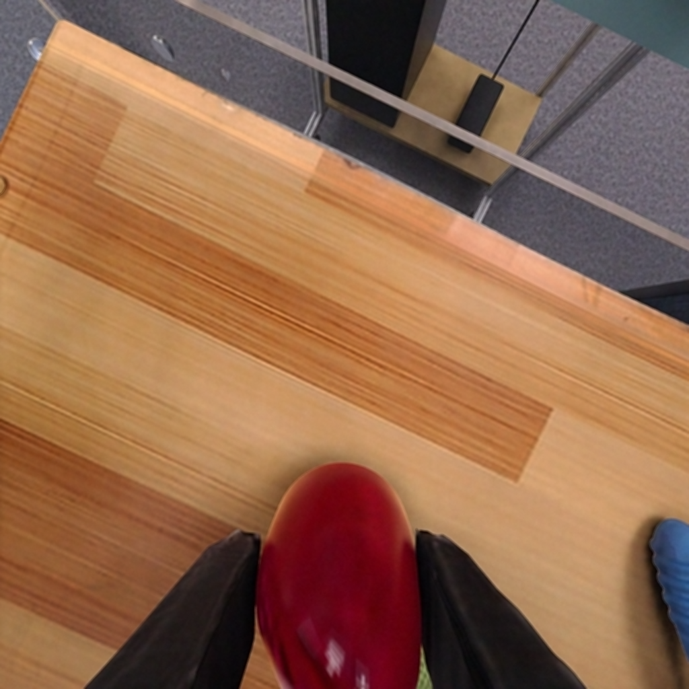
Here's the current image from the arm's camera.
the spot at column 36, row 104 or the spot at column 515, row 122 in front: the spot at column 36, row 104
the spot at column 120, row 270 depth value: 96 millimetres
depth to the spot at column 275, row 463: 98 millimetres
how much farther the spot at column 274, row 418 is than the spot at column 424, row 549: 36 millimetres
the spot at column 650, row 576 depth (from camera): 100 millimetres
